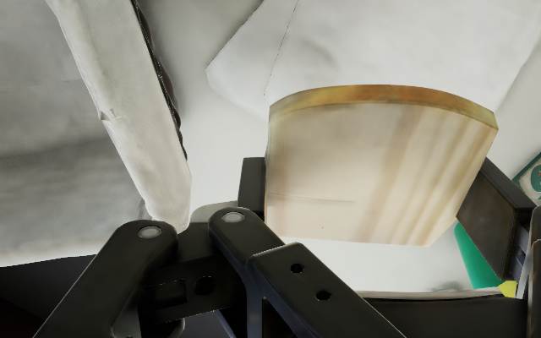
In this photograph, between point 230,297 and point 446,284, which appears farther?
point 446,284

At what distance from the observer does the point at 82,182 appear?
0.917 ft

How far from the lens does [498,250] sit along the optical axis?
13.8cm

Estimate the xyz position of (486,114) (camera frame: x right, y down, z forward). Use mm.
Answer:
(57, -14, 138)

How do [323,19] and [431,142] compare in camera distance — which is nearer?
[431,142]

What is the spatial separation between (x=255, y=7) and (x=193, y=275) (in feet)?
0.59

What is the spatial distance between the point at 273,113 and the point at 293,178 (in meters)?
0.03

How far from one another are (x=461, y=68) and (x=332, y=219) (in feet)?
0.47

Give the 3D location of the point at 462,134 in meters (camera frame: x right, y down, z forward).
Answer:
(0.051, -0.009, 0.139)

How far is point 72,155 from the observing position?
301 mm

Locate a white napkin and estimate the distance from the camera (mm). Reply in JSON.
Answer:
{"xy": [241, 84], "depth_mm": 284}

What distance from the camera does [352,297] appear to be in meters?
0.09

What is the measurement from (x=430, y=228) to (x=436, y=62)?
0.415 ft

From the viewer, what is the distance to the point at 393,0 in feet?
0.83

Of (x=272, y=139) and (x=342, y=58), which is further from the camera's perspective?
(x=342, y=58)

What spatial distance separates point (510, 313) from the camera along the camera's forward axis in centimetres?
9.2

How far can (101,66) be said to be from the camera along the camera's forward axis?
0.19m

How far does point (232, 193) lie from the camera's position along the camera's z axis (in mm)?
334
